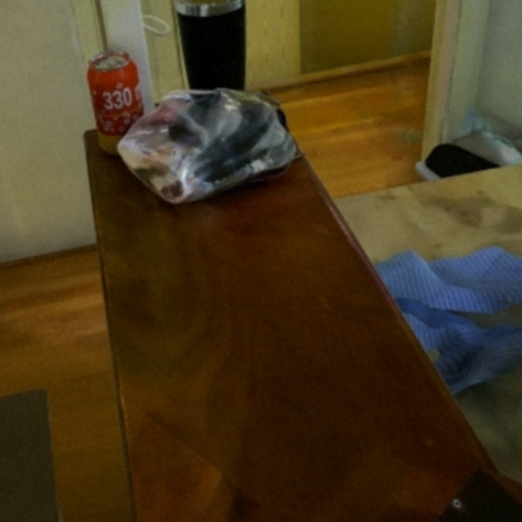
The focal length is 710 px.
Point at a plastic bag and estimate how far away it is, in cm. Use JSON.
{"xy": [193, 140], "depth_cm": 80.3}
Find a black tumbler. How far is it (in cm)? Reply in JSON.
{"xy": [207, 26], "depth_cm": 87.0}
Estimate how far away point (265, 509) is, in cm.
50.9
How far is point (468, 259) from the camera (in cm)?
90.8
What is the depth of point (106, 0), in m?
0.883
